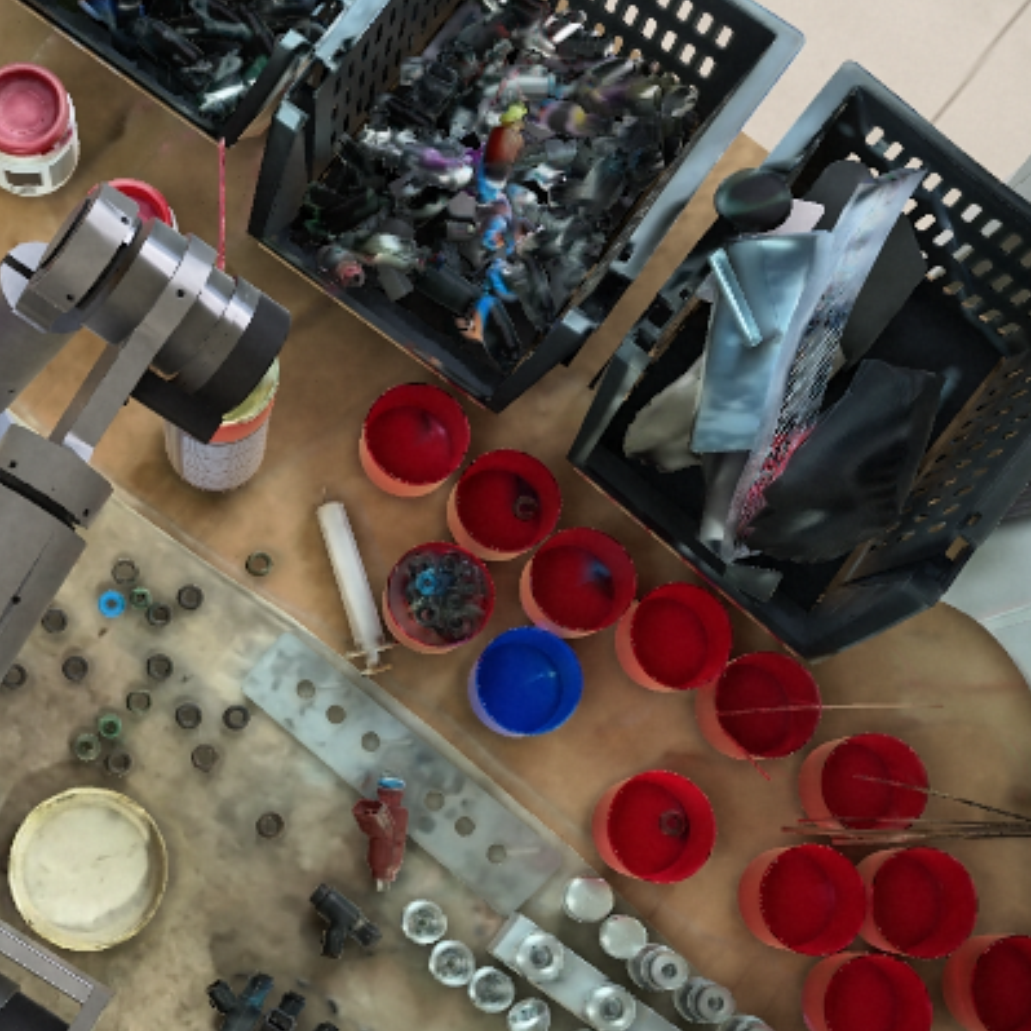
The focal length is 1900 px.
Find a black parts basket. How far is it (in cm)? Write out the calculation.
Location: (735, 78)
Edges: (349, 8), (663, 235)
Apparent size = √((663 − 349)² + (235 − 8)²) = 387 px
Actual size ≈ 19.3 cm
Depth = focal length × actual size ÷ apparent size = 1900 × 19.3 ÷ 387 = 94.8 cm
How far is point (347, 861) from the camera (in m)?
0.99
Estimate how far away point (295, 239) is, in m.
1.02
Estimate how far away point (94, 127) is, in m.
1.07
